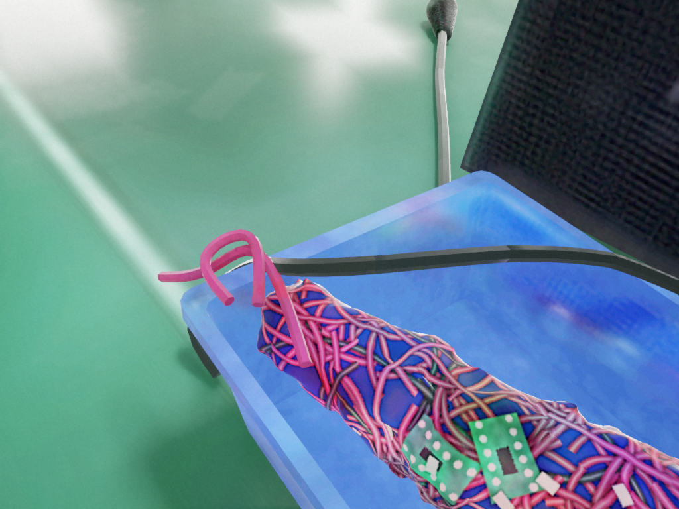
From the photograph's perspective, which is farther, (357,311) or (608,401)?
(608,401)

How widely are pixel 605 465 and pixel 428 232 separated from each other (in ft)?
0.36

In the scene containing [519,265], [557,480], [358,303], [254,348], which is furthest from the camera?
[519,265]

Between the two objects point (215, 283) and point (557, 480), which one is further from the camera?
point (215, 283)

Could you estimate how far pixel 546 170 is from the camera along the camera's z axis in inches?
11.07

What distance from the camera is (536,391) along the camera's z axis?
0.23 meters

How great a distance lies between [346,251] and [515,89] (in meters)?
0.13

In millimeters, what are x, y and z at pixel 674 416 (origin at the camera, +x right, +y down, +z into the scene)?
(115, 56, 205)

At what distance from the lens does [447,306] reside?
25.3 centimetres

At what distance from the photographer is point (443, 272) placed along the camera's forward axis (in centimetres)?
24.2

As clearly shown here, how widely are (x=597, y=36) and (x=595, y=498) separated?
184 mm

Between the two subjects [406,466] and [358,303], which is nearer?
[406,466]

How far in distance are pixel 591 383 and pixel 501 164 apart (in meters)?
0.12

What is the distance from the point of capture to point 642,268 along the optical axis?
0.19 metres

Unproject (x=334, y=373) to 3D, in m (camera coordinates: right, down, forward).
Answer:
(-0.001, 0.031, 0.158)

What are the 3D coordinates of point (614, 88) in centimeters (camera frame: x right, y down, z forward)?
(11.1, -6.7, 24.3)

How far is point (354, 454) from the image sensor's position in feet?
0.64

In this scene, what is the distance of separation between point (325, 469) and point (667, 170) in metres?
0.18

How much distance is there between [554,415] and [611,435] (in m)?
0.01

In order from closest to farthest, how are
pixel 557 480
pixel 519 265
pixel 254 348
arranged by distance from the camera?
pixel 557 480 < pixel 254 348 < pixel 519 265

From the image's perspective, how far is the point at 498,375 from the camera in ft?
0.75

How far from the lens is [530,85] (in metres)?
0.27

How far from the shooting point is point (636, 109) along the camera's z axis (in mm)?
240
